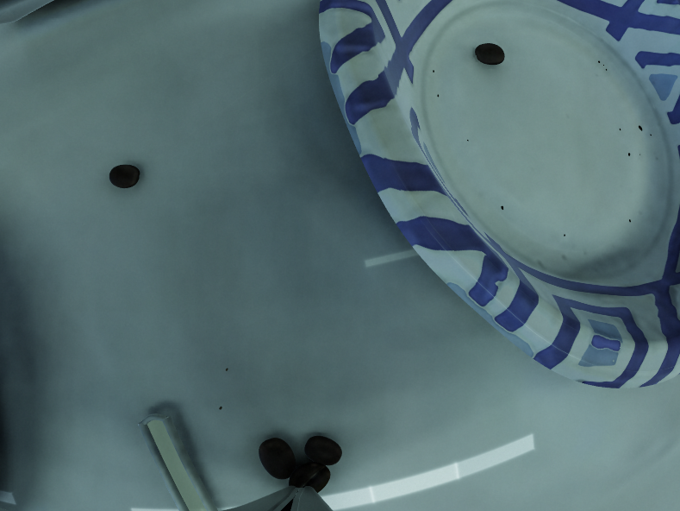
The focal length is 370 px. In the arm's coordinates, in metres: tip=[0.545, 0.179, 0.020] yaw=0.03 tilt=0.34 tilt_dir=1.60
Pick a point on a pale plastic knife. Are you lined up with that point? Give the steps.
Pale plastic knife: at (170, 467)
Where the gripper would land: (302, 491)
Offset right in the picture ≈ -0.036 m
Offset up in the picture ≈ 0.002 m
Picture right, in the arm's axes = (cos(yaw), sin(yaw)) = (cos(0.03), sin(0.03)) = (1.000, 0.030)
Picture up, in the arm's axes = (-sin(yaw), cos(yaw)) = (-0.030, 1.000)
Move = offset right · picture right + offset up · picture up = -0.036 · (1.000, 0.030) + 0.002 · (-0.030, 1.000) = (-0.036, 0.001) m
Target = tip + move = (0.545, 0.179) + (-0.036, 0.001) = (0.509, 0.180) m
Length of the move = √((-0.036)² + 0.001²) = 0.036 m
Lined up (within 0.02 m)? 0.036 ≥ 0.02, so no
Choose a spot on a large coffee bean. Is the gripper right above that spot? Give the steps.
Large coffee bean: at (279, 460)
Where the gripper would land: (302, 491)
Offset right in the picture ≈ -0.006 m
Offset up in the picture ≈ 0.009 m
Picture right, in the arm's axes = (cos(yaw), sin(yaw)) = (cos(0.03), sin(0.03)) = (1.000, 0.030)
Picture up, in the arm's axes = (-sin(yaw), cos(yaw)) = (-0.030, 1.000)
Move = offset right · picture right + offset up · picture up = -0.006 · (1.000, 0.030) + 0.009 · (-0.030, 1.000) = (-0.006, 0.009) m
Target = tip + move = (0.545, 0.179) + (-0.006, 0.009) = (0.539, 0.188) m
Length of the move = √((-0.006)² + 0.009²) = 0.011 m
Lined up (within 0.02 m)? 0.011 < 0.02, so yes
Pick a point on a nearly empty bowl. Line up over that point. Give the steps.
Nearly empty bowl: at (644, 248)
Where the gripper would land: (302, 491)
Offset right in the picture ≈ 0.107 m
Offset up in the picture ≈ 0.062 m
Picture right, in the arm's axes = (cos(yaw), sin(yaw)) = (cos(0.03), sin(0.03)) = (1.000, 0.030)
Picture up, in the arm's axes = (-sin(yaw), cos(yaw)) = (-0.030, 1.000)
Move = offset right · picture right + offset up · picture up = 0.107 · (1.000, 0.030) + 0.062 · (-0.030, 1.000) = (0.105, 0.065) m
Target = tip + move = (0.545, 0.179) + (0.105, 0.065) = (0.650, 0.244) m
Length of the move = √(0.105² + 0.065²) = 0.123 m
Lined up before moving (within 0.02 m)? 0.123 ≥ 0.02, so no
